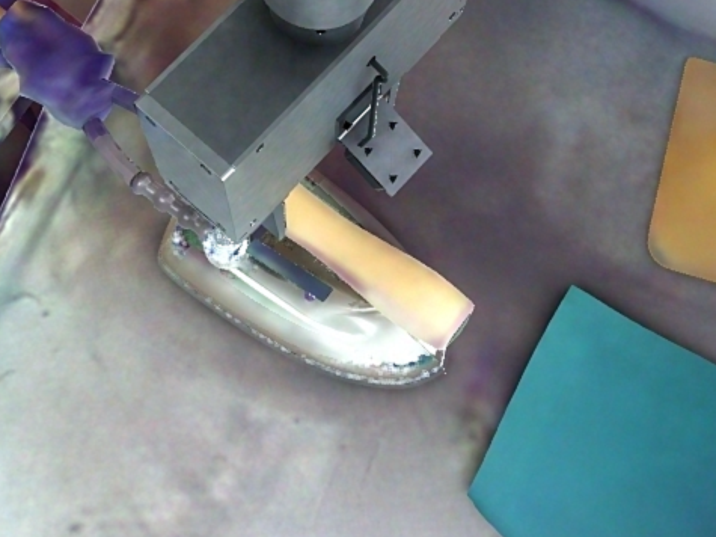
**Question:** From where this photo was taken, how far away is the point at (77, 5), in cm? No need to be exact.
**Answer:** 160

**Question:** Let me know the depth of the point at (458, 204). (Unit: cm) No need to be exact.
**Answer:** 77

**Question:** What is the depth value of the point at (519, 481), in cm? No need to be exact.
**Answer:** 71

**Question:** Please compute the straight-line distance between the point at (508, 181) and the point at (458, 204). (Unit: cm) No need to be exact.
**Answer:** 4

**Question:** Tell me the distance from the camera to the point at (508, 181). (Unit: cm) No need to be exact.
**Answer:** 77

